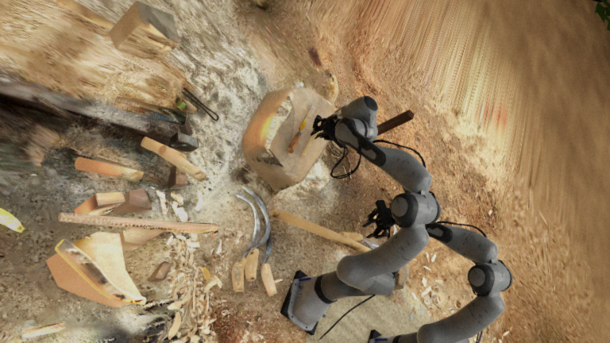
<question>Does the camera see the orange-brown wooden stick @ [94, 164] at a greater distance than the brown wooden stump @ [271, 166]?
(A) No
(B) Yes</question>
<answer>A</answer>
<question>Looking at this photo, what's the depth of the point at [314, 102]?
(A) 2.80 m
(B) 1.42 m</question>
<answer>A</answer>
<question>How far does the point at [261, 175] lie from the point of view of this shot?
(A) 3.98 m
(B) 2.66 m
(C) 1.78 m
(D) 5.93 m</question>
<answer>B</answer>
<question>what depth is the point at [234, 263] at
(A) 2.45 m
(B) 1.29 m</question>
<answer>A</answer>
